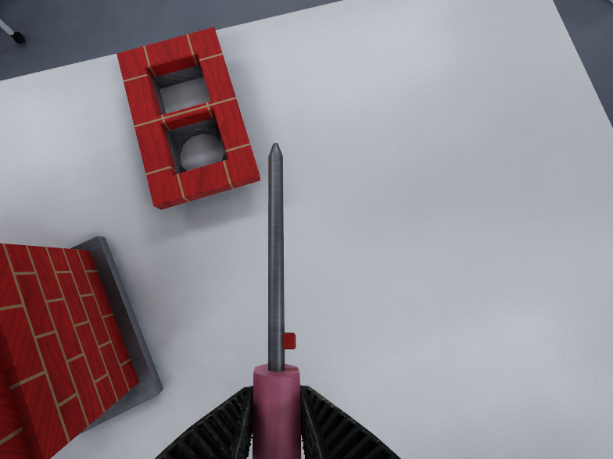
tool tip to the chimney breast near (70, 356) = 13.2 cm.
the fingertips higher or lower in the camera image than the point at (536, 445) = Higher.
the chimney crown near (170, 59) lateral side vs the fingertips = Left.
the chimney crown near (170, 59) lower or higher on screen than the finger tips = Higher.
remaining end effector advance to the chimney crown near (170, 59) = 18.4 cm.
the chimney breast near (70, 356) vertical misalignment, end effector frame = Down by 3.3 cm.
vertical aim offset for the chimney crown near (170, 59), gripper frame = Up by 14.1 cm.
